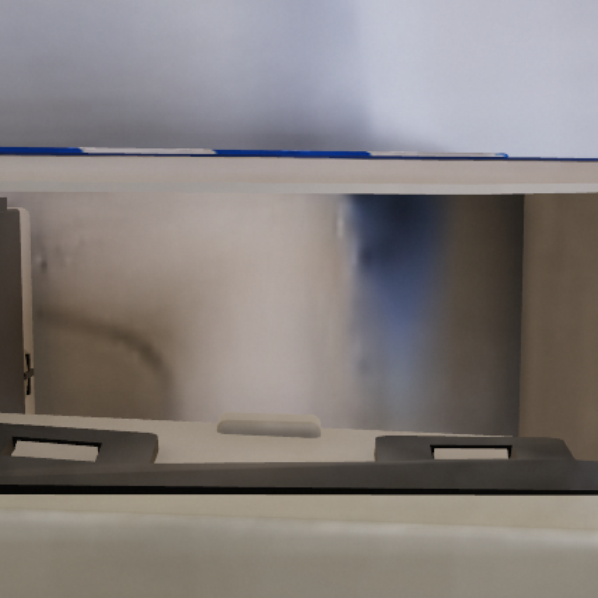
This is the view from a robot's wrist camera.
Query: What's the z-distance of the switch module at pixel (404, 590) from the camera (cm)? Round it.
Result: 7 cm.
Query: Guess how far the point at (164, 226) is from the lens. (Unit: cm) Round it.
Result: 15 cm.
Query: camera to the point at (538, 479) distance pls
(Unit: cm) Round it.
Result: 8 cm.
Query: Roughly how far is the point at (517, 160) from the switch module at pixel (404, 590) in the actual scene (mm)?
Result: 49 mm.
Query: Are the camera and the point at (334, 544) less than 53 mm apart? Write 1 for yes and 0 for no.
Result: 0
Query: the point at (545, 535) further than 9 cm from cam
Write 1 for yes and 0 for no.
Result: 0
